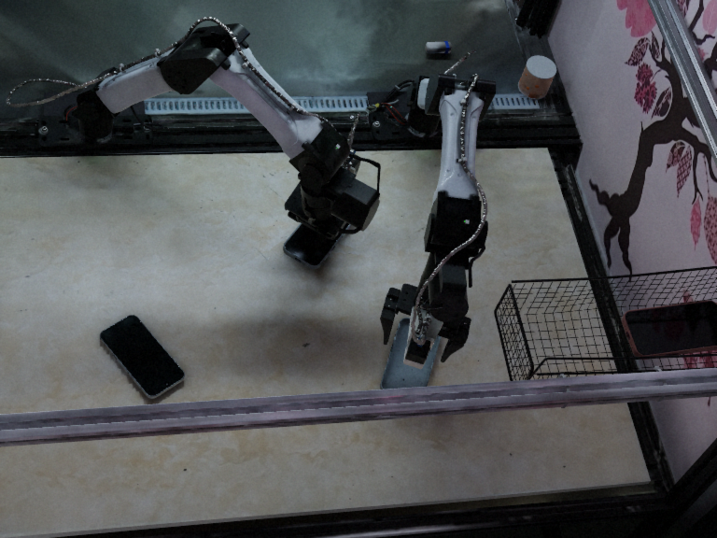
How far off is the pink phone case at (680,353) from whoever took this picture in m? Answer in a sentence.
The camera is 1.62 metres from the pink phone case at (680,353).
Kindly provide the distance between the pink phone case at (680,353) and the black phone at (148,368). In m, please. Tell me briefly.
About 0.81 metres apart.
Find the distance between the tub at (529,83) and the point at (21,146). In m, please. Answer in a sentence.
I get 0.97 metres.
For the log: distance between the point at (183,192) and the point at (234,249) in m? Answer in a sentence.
They're about 0.15 metres apart.
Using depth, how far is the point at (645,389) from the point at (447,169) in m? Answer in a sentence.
That's roughly 0.46 metres.
